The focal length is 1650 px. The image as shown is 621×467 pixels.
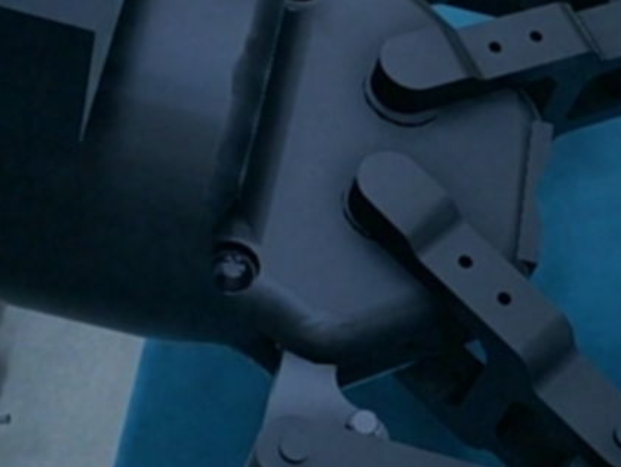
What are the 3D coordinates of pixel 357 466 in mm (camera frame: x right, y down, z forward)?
(7, 36, 255)

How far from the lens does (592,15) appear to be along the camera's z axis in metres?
0.316

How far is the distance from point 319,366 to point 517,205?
0.048 metres

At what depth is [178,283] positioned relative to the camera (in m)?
0.270

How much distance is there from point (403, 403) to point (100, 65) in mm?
134

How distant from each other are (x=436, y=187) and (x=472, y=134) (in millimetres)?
23

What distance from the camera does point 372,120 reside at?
0.961 ft

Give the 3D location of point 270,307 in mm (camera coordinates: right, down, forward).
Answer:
(-7, 12, 270)

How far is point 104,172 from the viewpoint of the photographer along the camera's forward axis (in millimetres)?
260

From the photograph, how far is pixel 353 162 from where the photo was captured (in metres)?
0.287

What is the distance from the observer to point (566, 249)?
1.144 feet

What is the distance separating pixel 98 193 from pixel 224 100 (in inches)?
0.97

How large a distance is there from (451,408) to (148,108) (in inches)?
3.06

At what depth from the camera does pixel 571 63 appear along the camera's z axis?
0.305m

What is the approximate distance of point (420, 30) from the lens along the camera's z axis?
0.295 m

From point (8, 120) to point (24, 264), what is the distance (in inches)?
1.98

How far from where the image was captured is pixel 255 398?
352mm

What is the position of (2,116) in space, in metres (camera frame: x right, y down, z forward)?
(-0.042, -0.016, 0.225)
